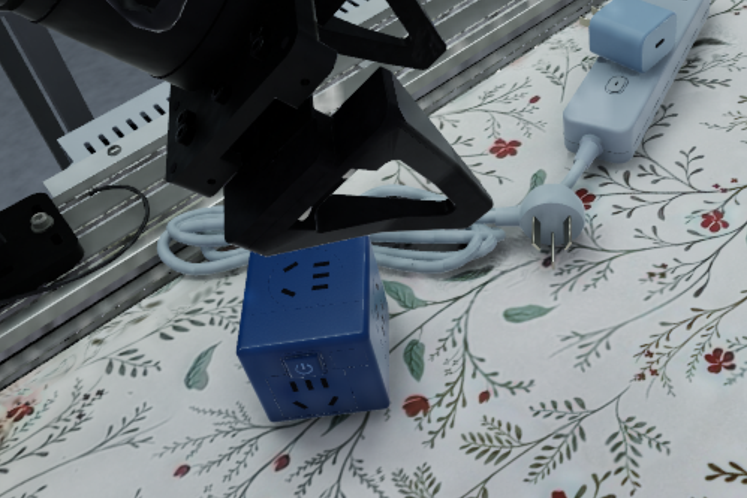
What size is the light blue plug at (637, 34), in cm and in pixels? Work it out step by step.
True span ≈ 5.4 cm
Edge pixels: (592, 16), (672, 48)
Apparent span = √((672 - 592)² + (48 - 16)²) = 86 px
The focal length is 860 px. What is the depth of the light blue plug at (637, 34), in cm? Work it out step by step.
Distance = focal length × true span / apparent span = 860 × 5.4 / 86 = 54.0 cm
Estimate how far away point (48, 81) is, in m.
0.816
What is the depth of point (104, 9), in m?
0.225
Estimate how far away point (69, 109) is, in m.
0.843
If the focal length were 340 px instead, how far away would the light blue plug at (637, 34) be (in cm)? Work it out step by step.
Distance = focal length × true span / apparent span = 340 × 5.4 / 86 = 21.3 cm
